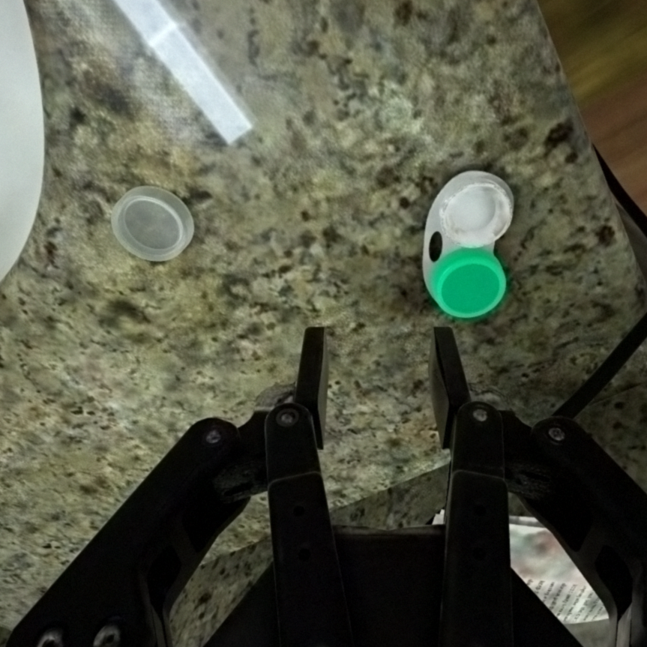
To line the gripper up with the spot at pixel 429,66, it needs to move 1.8 cm right.
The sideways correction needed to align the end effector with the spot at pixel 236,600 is 8.7 cm left.
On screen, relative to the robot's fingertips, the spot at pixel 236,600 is lower.
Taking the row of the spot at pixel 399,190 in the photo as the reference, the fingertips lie below it.
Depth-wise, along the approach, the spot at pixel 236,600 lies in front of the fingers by 0.8 cm.
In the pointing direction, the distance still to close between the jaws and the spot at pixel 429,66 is 5.1 cm.
